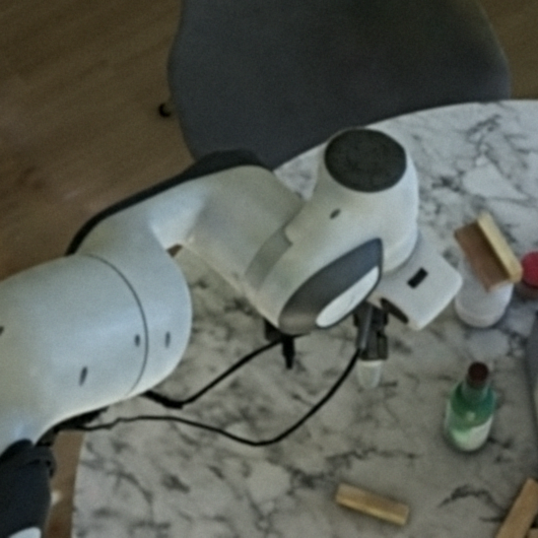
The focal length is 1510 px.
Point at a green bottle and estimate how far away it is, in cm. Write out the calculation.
Position in the image: (478, 406)
Edges: (447, 409), (491, 417)
Size in the image = sqrt((491 - 447)^2 + (417 - 409)^2) = 45 px
True size ≈ 4.6 cm
Distance = focal length * true size / size in the image = 1510 * 4.6 / 45 = 154.4 cm
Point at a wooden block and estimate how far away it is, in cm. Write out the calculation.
Position in the image: (488, 224)
Edges: (481, 215), (517, 280)
Size in the image = sqrt((517 - 481)^2 + (280 - 215)^2) = 74 px
True size ≈ 7.9 cm
Distance = focal length * true size / size in the image = 1510 * 7.9 / 74 = 161.2 cm
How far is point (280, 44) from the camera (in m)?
2.37
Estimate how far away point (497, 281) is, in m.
1.57
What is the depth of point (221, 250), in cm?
127.4
